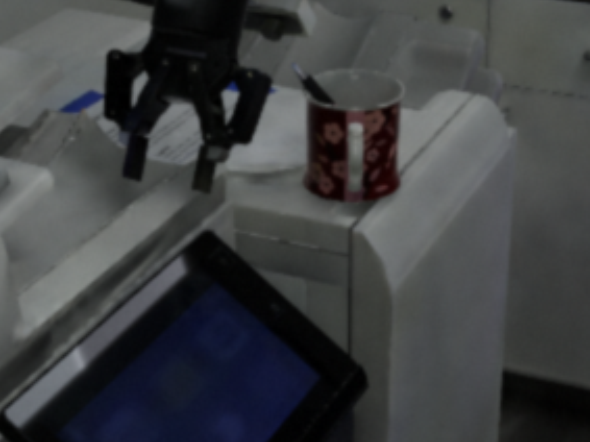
Prompt: For the log: distance between pixel (42, 367) and the red mug at (367, 172)?
Response: roughly 1.3 ft

Prompt: Estimate the distance between the camera and the red mug at (367, 172).
Response: I'd say 4.5 ft.

Prompt: Tell me how far into the scene pixel (463, 324) sits, measured from the camera.
Response: Maybe 5.2 ft.

Prompt: Quick one: how much further out is pixel (384, 430) than pixel (42, 367)?
Response: Just about 1.0 ft.

Prompt: What's the camera depth reading for pixel (238, 269)?
Response: It's about 3.9 ft away.

Prompt: Say how far pixel (382, 136) is from pixel (328, 280).
Response: Looks like 0.5 ft.

